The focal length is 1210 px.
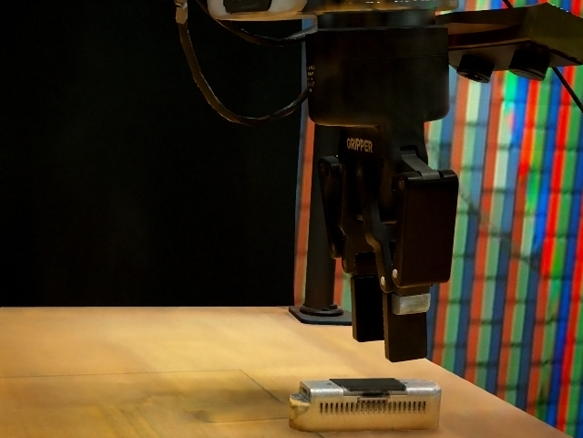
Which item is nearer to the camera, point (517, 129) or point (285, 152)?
point (285, 152)

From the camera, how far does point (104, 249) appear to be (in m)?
1.013

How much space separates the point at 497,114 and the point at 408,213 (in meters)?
0.662

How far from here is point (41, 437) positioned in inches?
24.37

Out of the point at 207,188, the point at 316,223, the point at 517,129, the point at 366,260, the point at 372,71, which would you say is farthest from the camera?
the point at 517,129

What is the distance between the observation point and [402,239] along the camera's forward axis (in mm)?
593

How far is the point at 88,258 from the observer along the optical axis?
1.010 metres

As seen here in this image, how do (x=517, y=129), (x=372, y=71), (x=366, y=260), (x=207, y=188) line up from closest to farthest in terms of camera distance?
1. (x=372, y=71)
2. (x=366, y=260)
3. (x=207, y=188)
4. (x=517, y=129)

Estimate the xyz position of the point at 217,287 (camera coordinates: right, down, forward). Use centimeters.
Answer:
(-6.4, 5.9, 104.8)

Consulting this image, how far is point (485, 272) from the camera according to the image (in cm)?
124.7

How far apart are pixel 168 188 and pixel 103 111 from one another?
85mm

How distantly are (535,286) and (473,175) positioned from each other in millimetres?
143

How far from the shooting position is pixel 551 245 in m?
1.271

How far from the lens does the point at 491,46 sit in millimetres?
646

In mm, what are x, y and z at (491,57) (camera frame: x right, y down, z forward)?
(111, -89, 673)

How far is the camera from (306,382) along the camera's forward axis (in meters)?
0.664

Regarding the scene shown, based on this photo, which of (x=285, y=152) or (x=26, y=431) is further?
(x=285, y=152)

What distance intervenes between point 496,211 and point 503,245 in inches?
1.45

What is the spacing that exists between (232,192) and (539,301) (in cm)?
40.5

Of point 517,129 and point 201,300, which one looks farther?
point 517,129

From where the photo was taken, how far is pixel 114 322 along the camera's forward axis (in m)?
0.918

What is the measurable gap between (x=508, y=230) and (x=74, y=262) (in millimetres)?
472

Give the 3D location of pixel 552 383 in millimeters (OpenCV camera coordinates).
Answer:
(280, 176, 1301)
